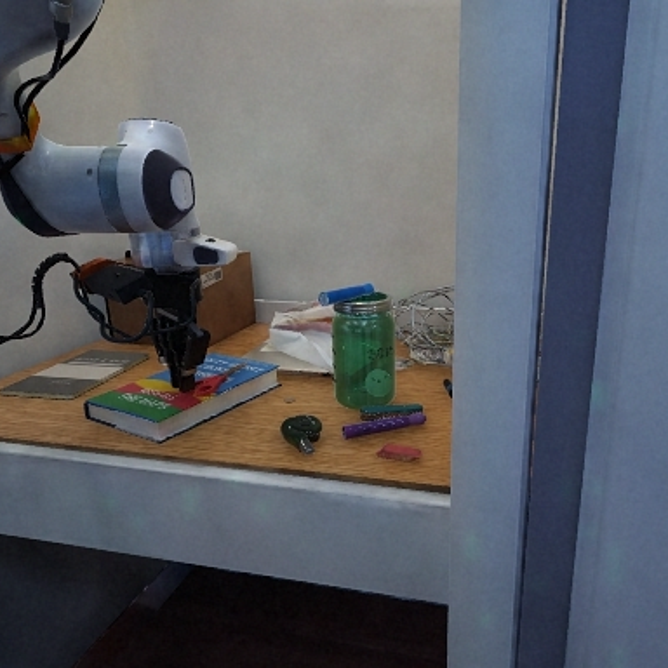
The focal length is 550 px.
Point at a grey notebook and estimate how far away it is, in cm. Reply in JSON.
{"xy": [56, 380], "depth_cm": 91.0}
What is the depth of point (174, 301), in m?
0.72
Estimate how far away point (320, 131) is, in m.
1.15
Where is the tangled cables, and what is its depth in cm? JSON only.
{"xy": [425, 340], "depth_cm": 104.5}
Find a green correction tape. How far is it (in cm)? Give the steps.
Pixel: (310, 427)
Endpoints: (282, 423), (320, 439)
Span in pixels = √((320 − 282)² + (439 − 423)²) = 41 px
Physical span ≈ 5.6 cm
Depth = focal length × physical span / span in pixels = 550 × 5.6 / 41 = 75.1 cm
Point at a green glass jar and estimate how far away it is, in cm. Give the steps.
Pixel: (355, 378)
Endpoints: (363, 315), (363, 406)
Span in pixels = 406 − 315 = 91 px
Physical span ≈ 13.6 cm
Depth = focal length × physical span / span in pixels = 550 × 13.6 / 91 = 82.2 cm
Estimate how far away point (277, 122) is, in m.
1.16
